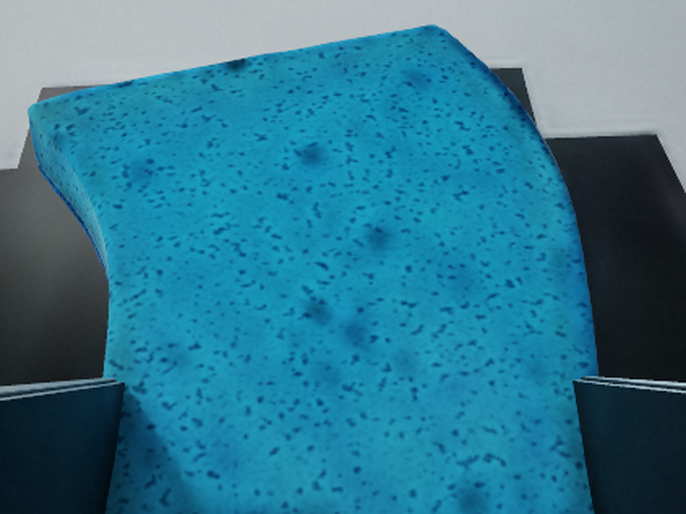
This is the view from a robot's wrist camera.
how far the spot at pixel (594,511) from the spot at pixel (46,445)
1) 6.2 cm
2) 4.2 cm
1
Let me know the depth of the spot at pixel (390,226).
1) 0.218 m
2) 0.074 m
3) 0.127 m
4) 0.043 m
3
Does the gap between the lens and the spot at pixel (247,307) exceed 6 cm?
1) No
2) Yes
2
